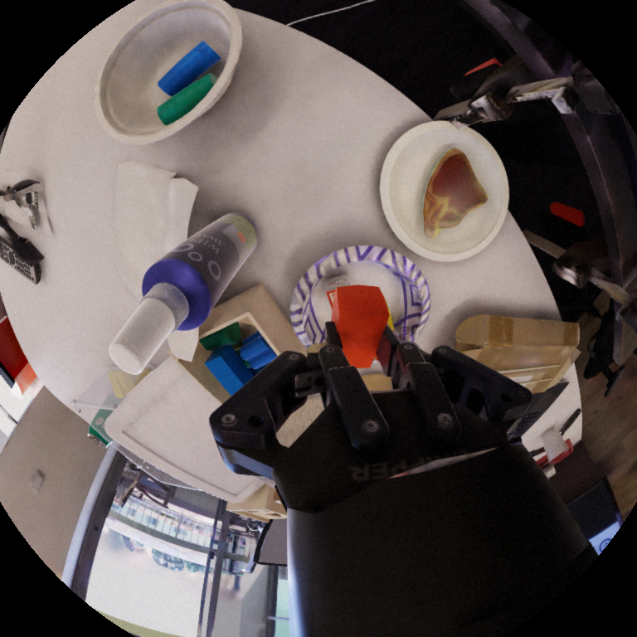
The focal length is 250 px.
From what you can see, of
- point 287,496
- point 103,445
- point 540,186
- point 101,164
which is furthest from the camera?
point 540,186

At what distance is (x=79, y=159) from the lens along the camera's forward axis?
17.6cm

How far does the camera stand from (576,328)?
27.6 cm

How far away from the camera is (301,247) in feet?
0.85

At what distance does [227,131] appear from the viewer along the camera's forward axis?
189 millimetres

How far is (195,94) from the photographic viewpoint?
137 millimetres

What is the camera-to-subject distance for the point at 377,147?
199 mm

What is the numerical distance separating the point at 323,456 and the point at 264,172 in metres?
0.24

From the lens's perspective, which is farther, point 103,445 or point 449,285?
point 103,445

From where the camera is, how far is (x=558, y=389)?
0.40m

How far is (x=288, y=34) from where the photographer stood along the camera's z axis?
0.13 meters

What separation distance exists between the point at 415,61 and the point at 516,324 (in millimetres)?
1025

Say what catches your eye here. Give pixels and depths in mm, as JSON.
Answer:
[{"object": "brown cardboard package", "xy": [536, 342], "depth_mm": 274}, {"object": "red block", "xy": [352, 308], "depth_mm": 141}, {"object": "purple spray bottle", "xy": [174, 283], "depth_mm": 128}]

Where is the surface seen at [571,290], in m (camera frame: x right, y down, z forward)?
(1.670, -0.183, 1.063)

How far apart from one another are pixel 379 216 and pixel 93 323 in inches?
18.97

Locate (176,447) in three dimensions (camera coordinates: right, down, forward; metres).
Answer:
(-0.227, 0.206, 0.324)

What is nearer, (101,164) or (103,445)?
(101,164)

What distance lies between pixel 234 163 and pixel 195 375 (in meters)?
0.25
